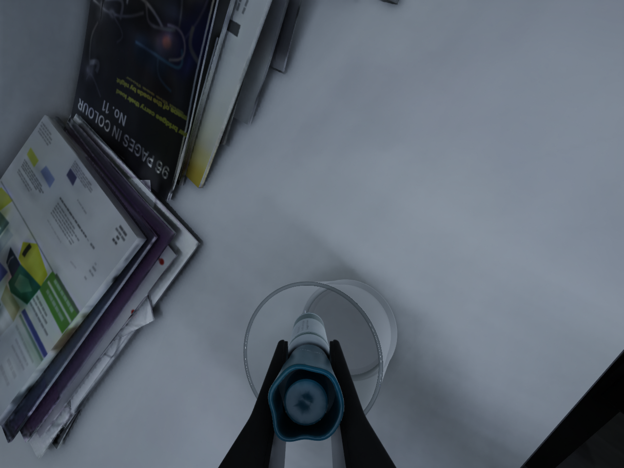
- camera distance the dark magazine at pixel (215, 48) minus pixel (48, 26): -8.0 centimetres
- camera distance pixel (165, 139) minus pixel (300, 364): 24.1 centimetres
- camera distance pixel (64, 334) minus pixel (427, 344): 6.9 centimetres
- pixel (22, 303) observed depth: 33.1 centimetres
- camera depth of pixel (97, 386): 34.7 centimetres
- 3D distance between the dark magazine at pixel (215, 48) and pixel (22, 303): 32.2 centimetres
